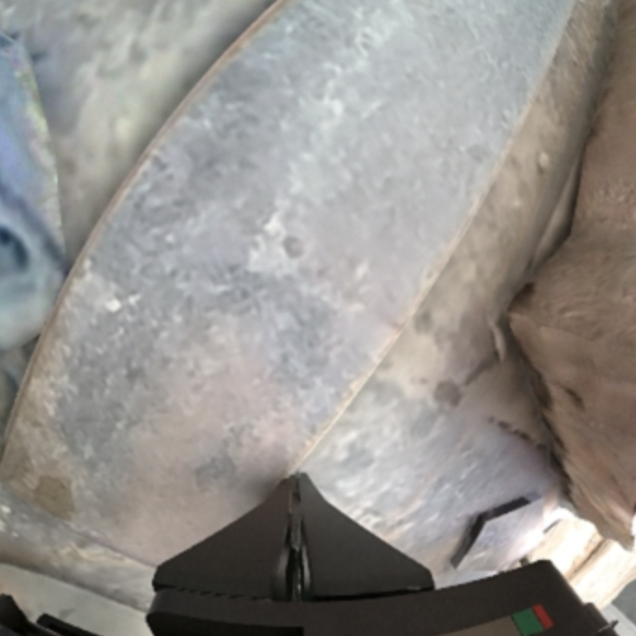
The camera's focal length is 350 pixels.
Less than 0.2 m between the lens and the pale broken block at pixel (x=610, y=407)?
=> Yep
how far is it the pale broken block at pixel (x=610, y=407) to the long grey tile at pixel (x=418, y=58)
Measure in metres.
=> 0.137
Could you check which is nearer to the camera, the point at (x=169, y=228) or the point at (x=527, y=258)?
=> point at (x=169, y=228)
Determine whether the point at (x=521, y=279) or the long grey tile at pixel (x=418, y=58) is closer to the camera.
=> long grey tile at pixel (x=418, y=58)
